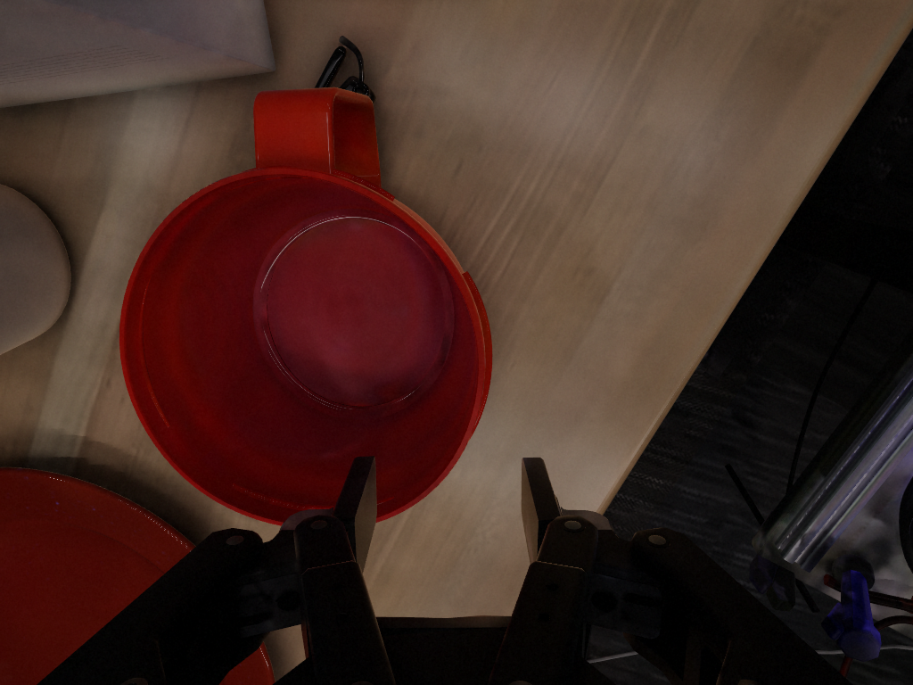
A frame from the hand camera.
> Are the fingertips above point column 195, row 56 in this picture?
No.
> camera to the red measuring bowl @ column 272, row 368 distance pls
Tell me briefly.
The depth is 325 mm.
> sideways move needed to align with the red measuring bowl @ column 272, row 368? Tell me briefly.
88 mm to the left, approximately.
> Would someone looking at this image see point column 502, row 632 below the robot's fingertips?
Yes.
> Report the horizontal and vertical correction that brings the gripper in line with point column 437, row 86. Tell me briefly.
Shift it 6 mm to the left and 126 mm up.
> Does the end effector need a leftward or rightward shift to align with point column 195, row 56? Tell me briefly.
My answer: left.
